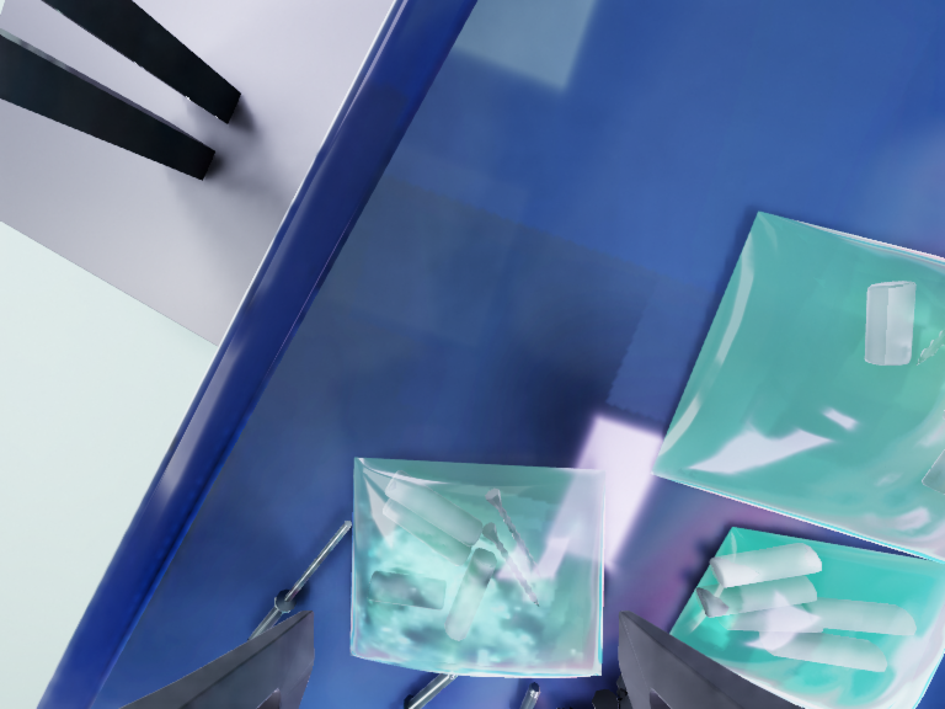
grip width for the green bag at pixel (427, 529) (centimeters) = 6.1
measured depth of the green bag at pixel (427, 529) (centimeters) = 7.6
